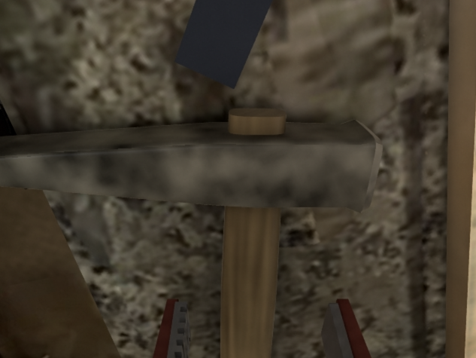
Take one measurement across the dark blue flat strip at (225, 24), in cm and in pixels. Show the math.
Physical span ≈ 2.4 cm
Edge pixels: (191, 10), (256, 38)
Span in pixels = √((256 − 191)² + (38 − 10)²) = 71 px
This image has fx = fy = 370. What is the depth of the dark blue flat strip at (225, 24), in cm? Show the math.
Depth = focal length × physical span / span in pixels = 370 × 2.4 / 71 = 12.5 cm
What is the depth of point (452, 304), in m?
0.180
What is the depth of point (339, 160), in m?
0.123
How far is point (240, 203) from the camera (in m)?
0.130
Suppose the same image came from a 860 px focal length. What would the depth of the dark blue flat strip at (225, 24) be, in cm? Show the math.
Depth = focal length × physical span / span in pixels = 860 × 2.4 / 71 = 29.1 cm
